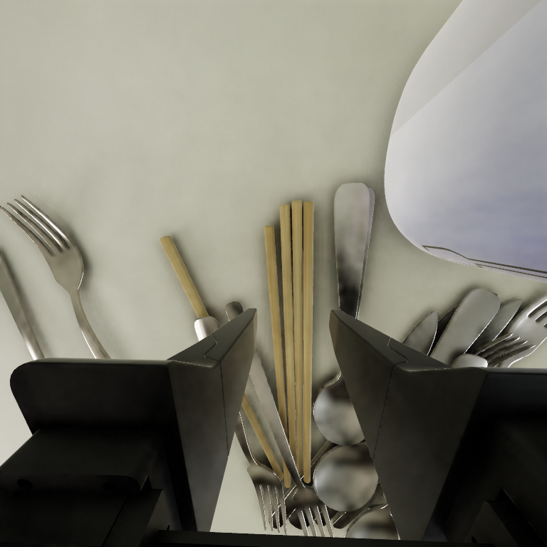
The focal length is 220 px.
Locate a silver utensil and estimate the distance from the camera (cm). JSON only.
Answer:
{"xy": [256, 473], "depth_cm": 16.9}

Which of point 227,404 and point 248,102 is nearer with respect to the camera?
point 227,404

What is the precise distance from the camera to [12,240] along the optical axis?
0.475ft

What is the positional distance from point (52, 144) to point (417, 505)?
0.744ft

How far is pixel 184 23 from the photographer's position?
0.378 feet

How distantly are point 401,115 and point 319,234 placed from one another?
6.5 cm

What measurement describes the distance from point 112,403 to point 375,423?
0.231 feet

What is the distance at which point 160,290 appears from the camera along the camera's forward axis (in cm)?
14.7

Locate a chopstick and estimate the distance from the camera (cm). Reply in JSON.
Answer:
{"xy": [189, 284], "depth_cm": 13.9}

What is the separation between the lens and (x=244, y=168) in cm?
12.8

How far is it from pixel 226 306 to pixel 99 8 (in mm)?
176

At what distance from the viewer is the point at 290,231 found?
134 mm

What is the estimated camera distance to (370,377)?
0.069 metres

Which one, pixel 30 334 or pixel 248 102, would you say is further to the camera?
pixel 30 334

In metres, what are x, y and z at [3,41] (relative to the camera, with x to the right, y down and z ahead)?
(-0.150, -0.129, 0.121)

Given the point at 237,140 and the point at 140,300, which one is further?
the point at 140,300

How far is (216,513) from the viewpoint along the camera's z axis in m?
0.185

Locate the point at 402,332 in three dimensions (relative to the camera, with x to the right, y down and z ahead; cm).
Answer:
(8.5, 3.9, 14.4)

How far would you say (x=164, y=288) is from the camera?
0.480 ft
